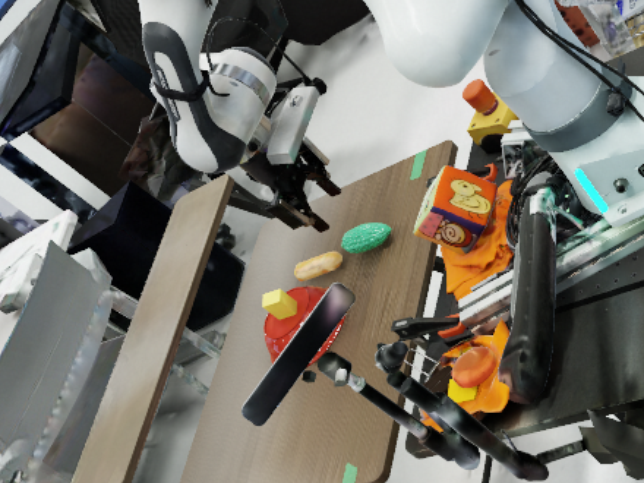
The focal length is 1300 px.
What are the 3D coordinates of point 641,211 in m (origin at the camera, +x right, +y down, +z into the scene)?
(0.373, -0.035, 1.496)

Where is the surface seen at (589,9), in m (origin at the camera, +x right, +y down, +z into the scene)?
(0.595, -0.518, 2.871)

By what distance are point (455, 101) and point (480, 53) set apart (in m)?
2.148

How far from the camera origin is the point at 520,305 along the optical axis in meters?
1.536

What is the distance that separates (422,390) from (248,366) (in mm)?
754

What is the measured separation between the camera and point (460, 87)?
3.530 meters

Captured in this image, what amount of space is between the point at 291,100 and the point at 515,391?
0.601m

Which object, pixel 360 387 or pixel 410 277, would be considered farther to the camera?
pixel 410 277

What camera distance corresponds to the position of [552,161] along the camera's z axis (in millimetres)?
1694

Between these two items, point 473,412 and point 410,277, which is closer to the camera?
point 473,412

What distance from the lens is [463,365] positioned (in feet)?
5.167

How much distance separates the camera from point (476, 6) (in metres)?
1.346

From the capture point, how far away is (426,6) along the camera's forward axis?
1335 millimetres

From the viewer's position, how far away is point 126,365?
6.934 feet

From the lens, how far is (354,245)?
6.680ft

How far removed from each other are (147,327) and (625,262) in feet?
2.937
